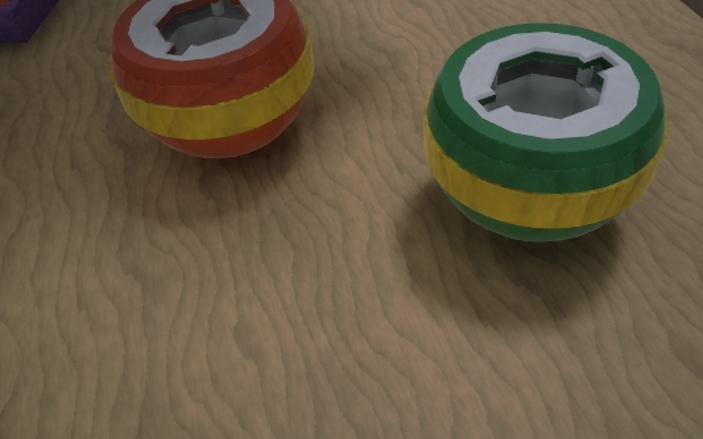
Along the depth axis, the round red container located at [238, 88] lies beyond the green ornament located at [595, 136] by 36 mm.
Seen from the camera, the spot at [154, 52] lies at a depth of 196 mm.
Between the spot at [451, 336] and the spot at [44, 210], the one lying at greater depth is the spot at [44, 210].
